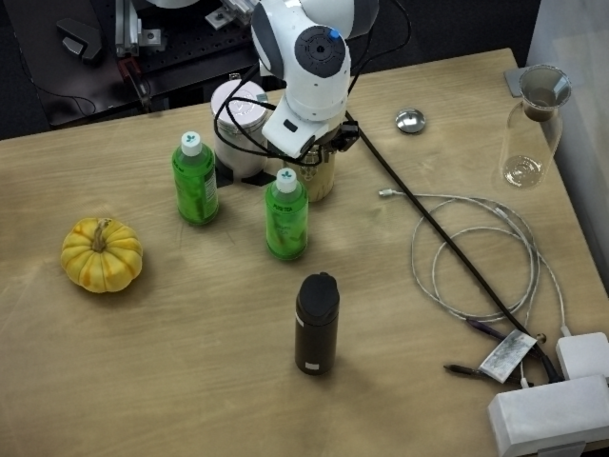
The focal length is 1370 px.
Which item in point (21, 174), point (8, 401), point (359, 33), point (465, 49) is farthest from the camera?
point (465, 49)

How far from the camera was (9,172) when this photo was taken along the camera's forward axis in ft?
7.558

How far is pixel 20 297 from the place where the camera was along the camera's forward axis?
2.186 meters

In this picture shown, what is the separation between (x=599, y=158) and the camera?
2212mm

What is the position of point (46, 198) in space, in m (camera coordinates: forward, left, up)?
(2.279, 0.431, 0.050)

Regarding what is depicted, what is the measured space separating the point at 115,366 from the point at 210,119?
485 mm

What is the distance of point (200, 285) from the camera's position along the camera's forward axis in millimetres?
2201

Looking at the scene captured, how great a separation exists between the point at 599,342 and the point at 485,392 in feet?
0.642

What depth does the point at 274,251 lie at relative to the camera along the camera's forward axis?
2212 millimetres

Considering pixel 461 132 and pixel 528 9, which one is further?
pixel 528 9

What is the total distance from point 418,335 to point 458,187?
28.8 centimetres

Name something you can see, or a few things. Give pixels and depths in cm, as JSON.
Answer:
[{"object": "yellow pumpkin", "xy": [115, 264], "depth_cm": 214.5}, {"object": "black power cable", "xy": [404, 188], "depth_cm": 228.3}, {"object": "hourglass-shaped container", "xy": [536, 85], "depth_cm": 213.5}, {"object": "clear container", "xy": [530, 159], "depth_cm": 219.9}, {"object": "black tumbler", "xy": [309, 343], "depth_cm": 202.4}, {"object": "green bottle", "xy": [292, 242], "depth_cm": 217.3}]

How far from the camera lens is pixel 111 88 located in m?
2.386

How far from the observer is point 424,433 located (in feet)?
6.820

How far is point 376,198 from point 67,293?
53.3 centimetres

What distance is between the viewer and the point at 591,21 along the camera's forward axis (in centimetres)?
213.0

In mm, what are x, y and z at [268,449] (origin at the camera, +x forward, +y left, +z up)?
(2062, 54, -334)

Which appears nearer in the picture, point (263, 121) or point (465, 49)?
point (263, 121)
